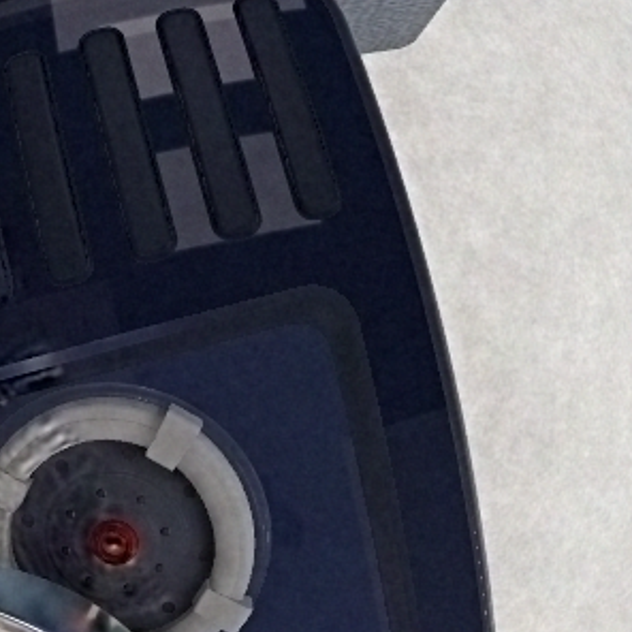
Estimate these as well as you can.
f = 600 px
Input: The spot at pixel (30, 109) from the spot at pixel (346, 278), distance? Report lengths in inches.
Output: 4.0 in.
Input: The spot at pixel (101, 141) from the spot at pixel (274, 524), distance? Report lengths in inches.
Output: 4.7 in.
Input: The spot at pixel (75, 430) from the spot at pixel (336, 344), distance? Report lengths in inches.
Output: 2.9 in.
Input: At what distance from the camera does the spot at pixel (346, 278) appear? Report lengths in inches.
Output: 6.5 in.
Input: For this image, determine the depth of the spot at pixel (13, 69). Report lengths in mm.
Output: 148 mm.
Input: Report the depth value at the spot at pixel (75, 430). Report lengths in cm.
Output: 14.5 cm.
